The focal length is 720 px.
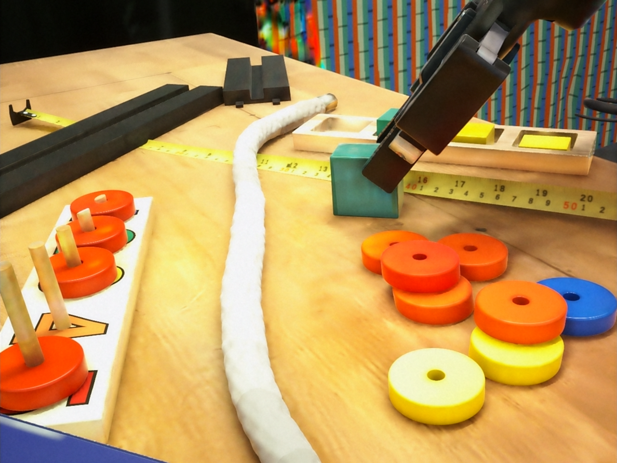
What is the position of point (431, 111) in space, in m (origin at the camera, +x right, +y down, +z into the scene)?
(0.059, -0.058, 0.347)

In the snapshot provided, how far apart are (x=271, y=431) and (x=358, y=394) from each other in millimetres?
52

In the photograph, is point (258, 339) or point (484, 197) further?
point (484, 197)

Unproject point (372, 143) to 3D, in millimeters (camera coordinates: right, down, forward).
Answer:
(39, -53, 438)

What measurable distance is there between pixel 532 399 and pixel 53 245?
260 millimetres

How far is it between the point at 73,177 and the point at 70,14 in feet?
2.227

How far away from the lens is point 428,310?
319mm

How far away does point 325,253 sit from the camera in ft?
1.286

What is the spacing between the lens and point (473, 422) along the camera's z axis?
26.2 centimetres

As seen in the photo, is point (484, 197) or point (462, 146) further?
point (462, 146)

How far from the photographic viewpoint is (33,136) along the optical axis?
63.3 centimetres

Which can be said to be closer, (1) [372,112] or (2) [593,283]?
(2) [593,283]

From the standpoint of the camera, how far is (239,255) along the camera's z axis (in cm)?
36.1

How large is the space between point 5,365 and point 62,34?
950 millimetres

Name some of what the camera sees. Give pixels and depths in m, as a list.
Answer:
- white rope [272, 434]: 0.239 m
- orange ring [493, 315]: 0.290 m
- tape measure [578, 196]: 0.404 m
- long black rail [77, 152]: 0.529 m
- yellow ring [424, 387]: 0.266 m
- short black rail [260, 87]: 0.726 m

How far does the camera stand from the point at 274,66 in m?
0.763

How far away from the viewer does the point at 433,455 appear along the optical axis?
248 mm

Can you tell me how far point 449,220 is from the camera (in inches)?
16.60
